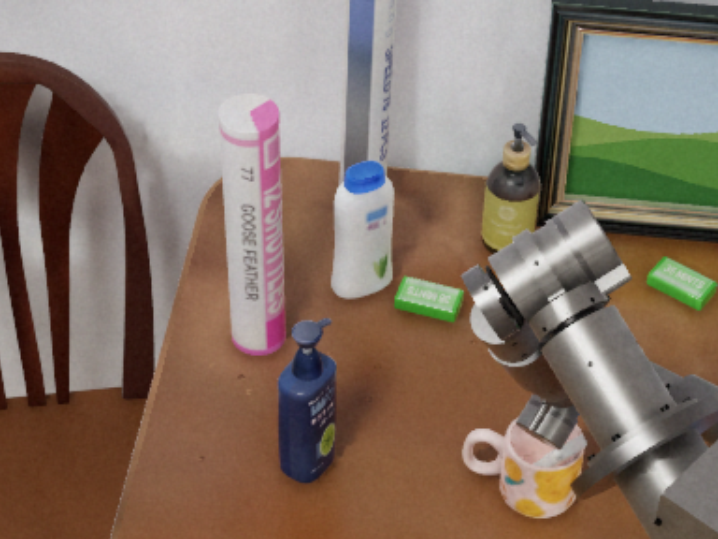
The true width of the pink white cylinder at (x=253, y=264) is 0.07 m.
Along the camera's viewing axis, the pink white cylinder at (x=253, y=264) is 2.42 m out.
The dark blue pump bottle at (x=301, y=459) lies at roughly 2.36 m from the camera.
